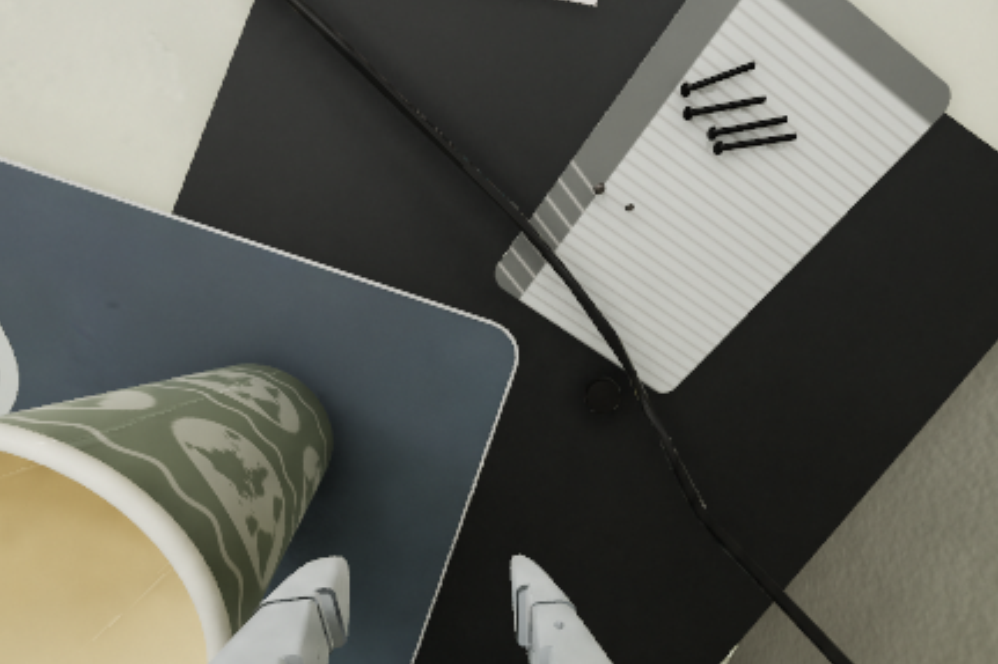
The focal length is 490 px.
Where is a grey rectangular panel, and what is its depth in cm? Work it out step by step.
Position in the image: (769, 204)
Opposite edges: (632, 77), (810, 247)
Span in pixels = √((810 - 632)² + (247 - 77)²) = 246 px
True span ≈ 8.1 cm
Depth = focal length × true span / span in pixels = 490 × 8.1 / 246 = 16.1 cm
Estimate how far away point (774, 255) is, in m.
0.167
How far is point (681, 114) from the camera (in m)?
0.156
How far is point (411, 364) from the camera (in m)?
0.178
